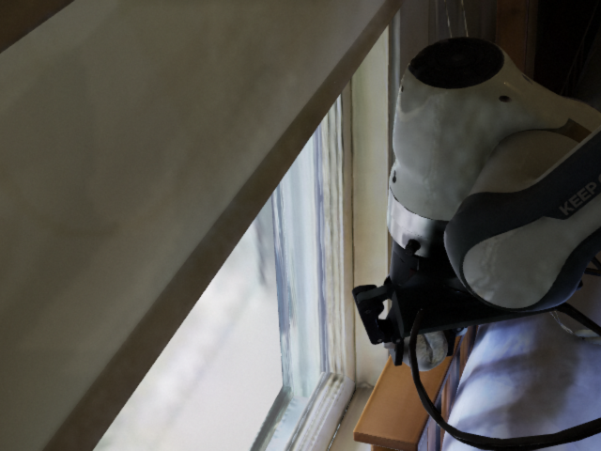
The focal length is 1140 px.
At what distance from the camera does the spot at x=138, y=355 appear? In centimeters, please.
Answer: 64.6
What's the distance from my viewpoint to the spot at x=442, y=414? In centimeters, please.
Answer: 139.6
Depth to the spot at x=523, y=178, please. In centimeters, please.
Answer: 79.1
